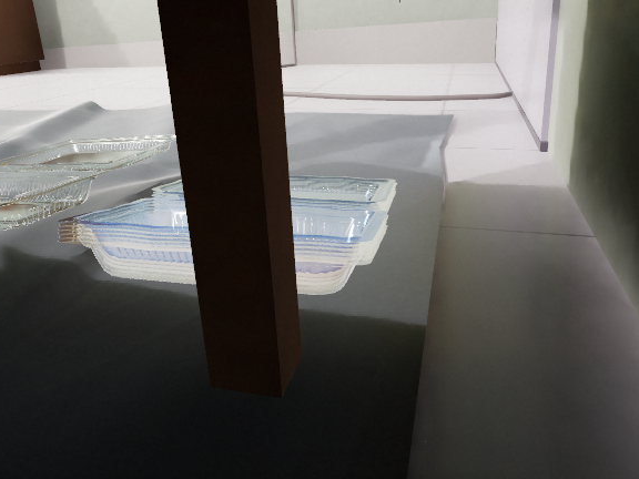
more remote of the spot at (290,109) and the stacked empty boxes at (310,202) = The spot at (290,109).
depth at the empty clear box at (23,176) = 532 mm.
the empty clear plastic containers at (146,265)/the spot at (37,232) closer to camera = The empty clear plastic containers at (146,265).
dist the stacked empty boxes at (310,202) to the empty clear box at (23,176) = 298 mm.
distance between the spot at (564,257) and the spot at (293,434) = 272 mm.
